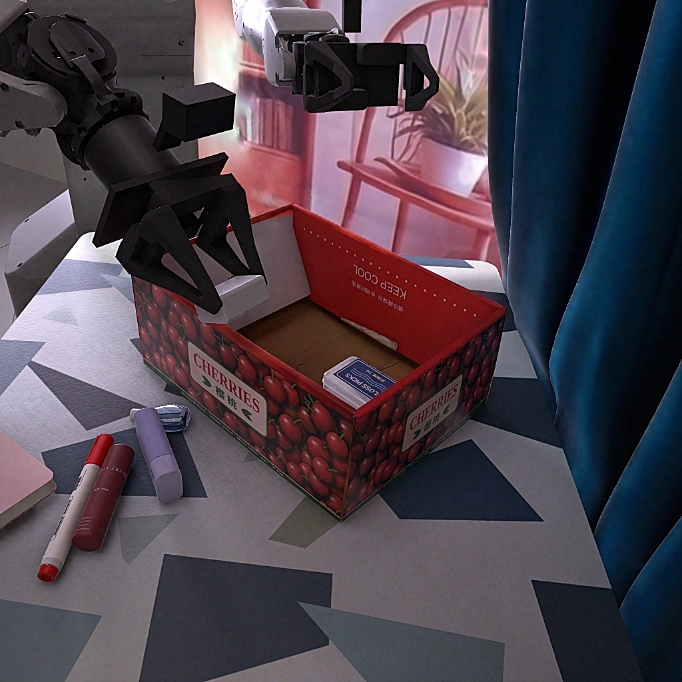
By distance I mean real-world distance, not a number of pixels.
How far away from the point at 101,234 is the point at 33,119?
0.339 ft

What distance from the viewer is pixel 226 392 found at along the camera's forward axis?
1.836 feet

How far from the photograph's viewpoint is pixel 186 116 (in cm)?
38.8

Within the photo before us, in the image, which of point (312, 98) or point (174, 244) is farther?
point (312, 98)

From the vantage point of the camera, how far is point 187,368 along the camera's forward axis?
59.5 cm

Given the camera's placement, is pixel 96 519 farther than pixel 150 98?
No

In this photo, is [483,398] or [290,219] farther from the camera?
[290,219]

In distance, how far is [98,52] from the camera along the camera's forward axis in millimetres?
461

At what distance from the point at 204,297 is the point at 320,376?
24.2cm

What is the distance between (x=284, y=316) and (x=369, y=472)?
291 millimetres

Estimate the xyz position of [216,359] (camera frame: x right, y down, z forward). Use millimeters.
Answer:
(-108, 17, 547)

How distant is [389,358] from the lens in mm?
699

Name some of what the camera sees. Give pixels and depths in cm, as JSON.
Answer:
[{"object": "lavender tube", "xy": [162, 485], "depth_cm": 50.8}, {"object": "white block", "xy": [250, 294], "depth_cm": 46.5}, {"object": "dark red cylinder tube", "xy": [104, 507], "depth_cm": 49.2}]

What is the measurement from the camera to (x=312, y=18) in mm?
823

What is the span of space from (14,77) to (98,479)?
31.1 centimetres

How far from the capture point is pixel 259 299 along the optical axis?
47.2 cm

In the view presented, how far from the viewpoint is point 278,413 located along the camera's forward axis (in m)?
0.514

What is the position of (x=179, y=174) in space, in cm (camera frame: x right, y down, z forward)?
(-11.6, -12.0, 45.2)
